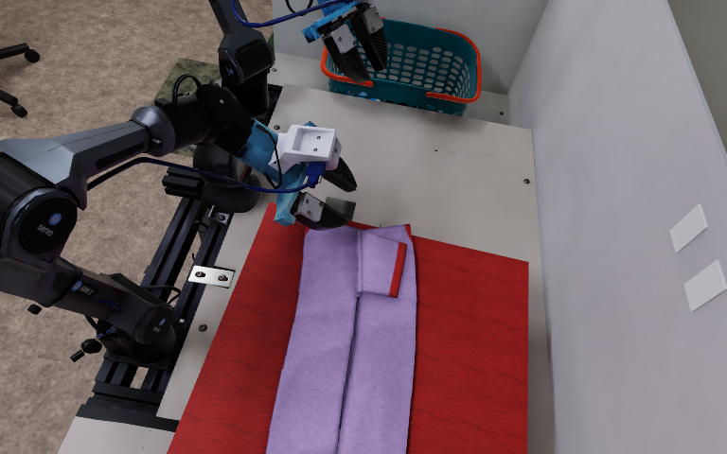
please estimate depth for the red board seen at (x=484, y=401)
Measure in millimetres. Return JSON. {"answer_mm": 680}
please estimate depth for the teal basket seen at (x=388, y=92)
Measure in millimetres. Return JSON. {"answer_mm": 1141}
please estimate depth for the spot at pixel (x=459, y=413)
Measure in millimetres. Return JSON. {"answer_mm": 667}
please estimate depth for the spot at pixel (x=722, y=326)
Measure in millimetres. Return JSON. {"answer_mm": 465}
please estimate depth for the spot at pixel (x=459, y=419)
Measure in millimetres. Return JSON. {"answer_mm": 663}
